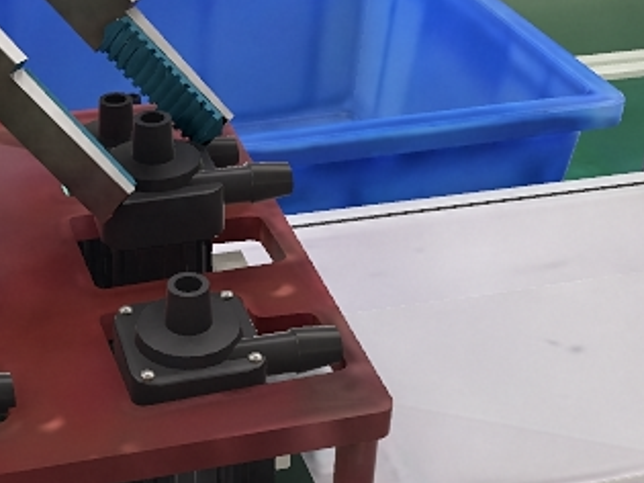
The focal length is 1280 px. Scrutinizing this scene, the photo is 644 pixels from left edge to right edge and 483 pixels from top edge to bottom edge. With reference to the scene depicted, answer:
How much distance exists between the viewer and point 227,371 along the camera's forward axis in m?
0.358

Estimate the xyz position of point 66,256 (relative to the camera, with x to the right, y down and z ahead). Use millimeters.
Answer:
(-83, 5, 412)

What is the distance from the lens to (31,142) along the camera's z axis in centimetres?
38.1

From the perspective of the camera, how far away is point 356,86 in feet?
3.507

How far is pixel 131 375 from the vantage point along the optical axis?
13.98 inches

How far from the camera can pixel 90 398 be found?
35.3cm

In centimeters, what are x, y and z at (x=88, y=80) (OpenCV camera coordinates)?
(-18.2, -12.5, 99.0)

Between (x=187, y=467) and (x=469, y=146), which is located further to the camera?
(x=469, y=146)

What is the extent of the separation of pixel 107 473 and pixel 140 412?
0.067 feet

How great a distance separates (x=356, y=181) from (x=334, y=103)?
33.9 centimetres

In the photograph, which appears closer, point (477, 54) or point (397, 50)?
point (477, 54)

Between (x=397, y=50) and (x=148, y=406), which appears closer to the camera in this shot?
(x=148, y=406)

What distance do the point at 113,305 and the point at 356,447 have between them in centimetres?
8.7

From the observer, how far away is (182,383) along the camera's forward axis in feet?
1.161

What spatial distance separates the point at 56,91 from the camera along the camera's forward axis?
38.74 inches

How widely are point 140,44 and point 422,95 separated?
22.34 inches

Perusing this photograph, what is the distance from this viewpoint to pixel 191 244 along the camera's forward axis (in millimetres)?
410

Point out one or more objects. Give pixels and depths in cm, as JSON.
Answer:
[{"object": "black pump", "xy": [164, 338], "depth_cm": 36.1}]
